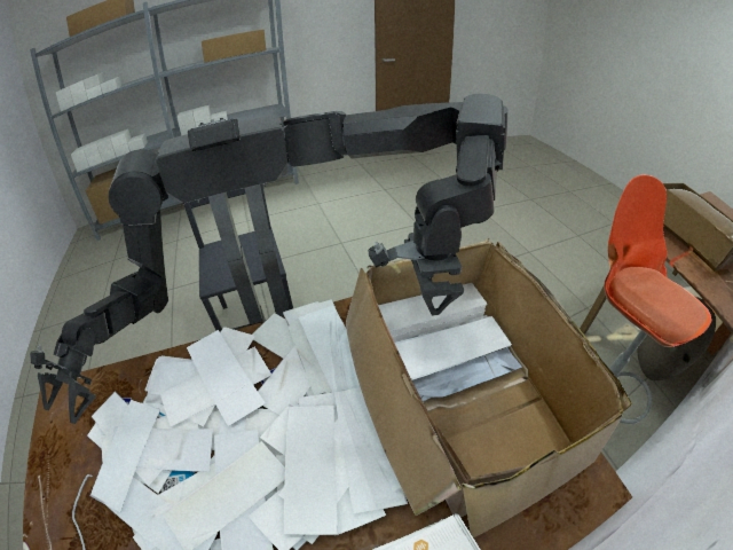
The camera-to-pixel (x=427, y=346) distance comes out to 77 cm.
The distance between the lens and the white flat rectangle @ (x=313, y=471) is 57 cm.
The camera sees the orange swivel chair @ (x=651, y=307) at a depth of 87 cm.
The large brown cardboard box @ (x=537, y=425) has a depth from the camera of 64 cm.
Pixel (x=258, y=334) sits 84 cm from the camera.
